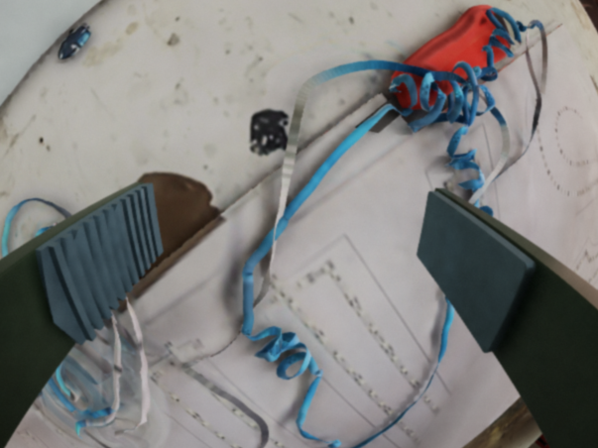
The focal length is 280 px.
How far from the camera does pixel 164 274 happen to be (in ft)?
0.514

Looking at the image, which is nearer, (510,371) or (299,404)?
(510,371)

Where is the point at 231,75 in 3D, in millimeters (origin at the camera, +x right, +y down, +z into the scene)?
(-42, -92, 154)

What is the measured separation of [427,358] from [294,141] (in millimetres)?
184

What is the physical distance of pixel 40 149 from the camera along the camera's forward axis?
0.142 metres

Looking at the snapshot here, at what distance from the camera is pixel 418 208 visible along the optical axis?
0.169 metres

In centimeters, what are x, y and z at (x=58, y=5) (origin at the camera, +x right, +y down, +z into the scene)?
(-17.6, -15.3, 10.2)

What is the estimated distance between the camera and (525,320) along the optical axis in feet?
0.129

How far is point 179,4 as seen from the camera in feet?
0.466

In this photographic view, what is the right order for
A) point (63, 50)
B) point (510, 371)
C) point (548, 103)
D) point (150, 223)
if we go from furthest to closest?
point (548, 103) → point (63, 50) → point (150, 223) → point (510, 371)

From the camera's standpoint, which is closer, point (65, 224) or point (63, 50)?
point (65, 224)

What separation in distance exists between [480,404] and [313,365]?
0.206 m

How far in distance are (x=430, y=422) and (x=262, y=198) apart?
0.250 meters

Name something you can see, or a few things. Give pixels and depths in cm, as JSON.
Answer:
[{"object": "small dark blue scrap", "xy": [80, 34], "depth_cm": 12.8}, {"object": "blue curled ribbon", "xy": [427, 119], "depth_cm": 14.6}, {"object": "long thin strip", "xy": [335, 71], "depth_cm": 13.2}]

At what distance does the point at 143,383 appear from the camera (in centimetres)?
14.0

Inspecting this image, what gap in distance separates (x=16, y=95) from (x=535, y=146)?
1.489ft

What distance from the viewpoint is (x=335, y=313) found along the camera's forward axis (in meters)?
0.171

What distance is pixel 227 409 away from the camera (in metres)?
0.172
